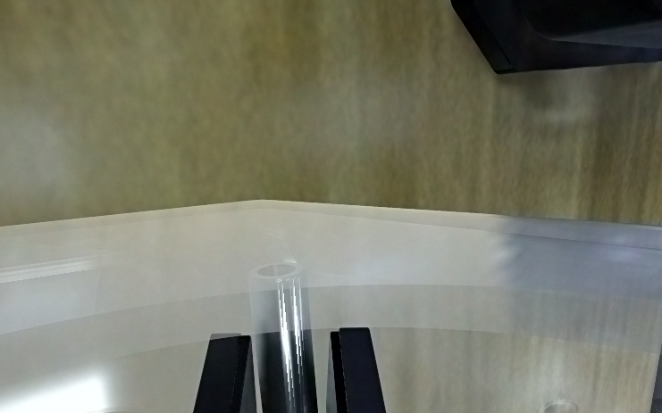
estimated depth of the surface at (171, 161) (centimetres)	7.9
depth order the surface at (262, 170) vs the surface at (609, 61) - farther	surface at (609, 61)
sensor-to-surface at (201, 13) distance (centimetres)	7.7
estimated 3D distance, the surface at (609, 61) to the surface at (262, 170) (centimetres)	10.3
depth reading for the surface at (507, 11) (centimetres)	10.5
camera-to-surface at (615, 30) distance (centimetres)	10.0
